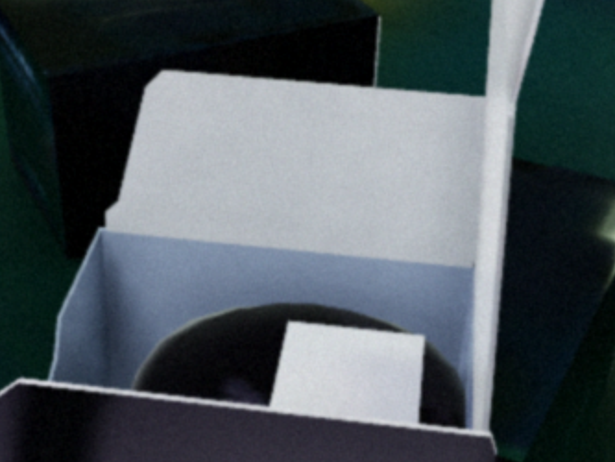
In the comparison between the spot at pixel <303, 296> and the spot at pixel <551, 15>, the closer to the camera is the spot at pixel <303, 296>.
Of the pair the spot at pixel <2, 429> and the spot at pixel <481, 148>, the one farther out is the spot at pixel <481, 148>.
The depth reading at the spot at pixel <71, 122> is 15.0 in.
